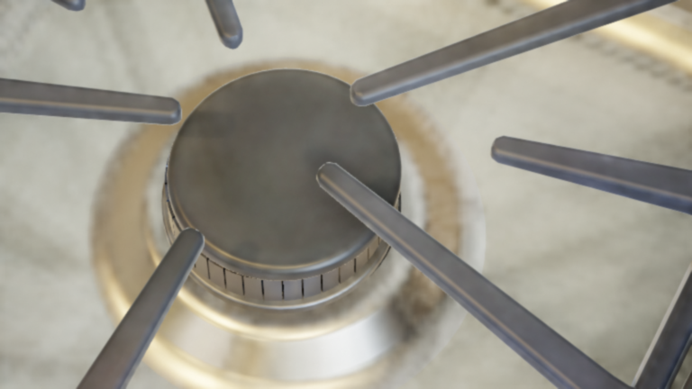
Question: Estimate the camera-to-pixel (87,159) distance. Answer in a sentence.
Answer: Along the camera's viewing axis, pixel (87,159) is 79.1 cm out.

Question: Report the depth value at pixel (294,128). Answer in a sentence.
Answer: Measured from the camera, pixel (294,128) is 75.0 cm away.

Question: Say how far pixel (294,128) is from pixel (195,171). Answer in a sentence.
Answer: As the crow flies, pixel (294,128) to pixel (195,171) is 3.1 cm.

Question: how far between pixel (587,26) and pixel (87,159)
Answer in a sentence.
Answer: A straight line from pixel (587,26) to pixel (87,159) would be 16.3 cm long.

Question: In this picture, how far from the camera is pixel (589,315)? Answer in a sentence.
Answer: Pixel (589,315) has a depth from the camera of 76.8 cm.

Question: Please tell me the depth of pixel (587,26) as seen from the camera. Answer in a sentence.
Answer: Pixel (587,26) sits 72.9 cm from the camera.

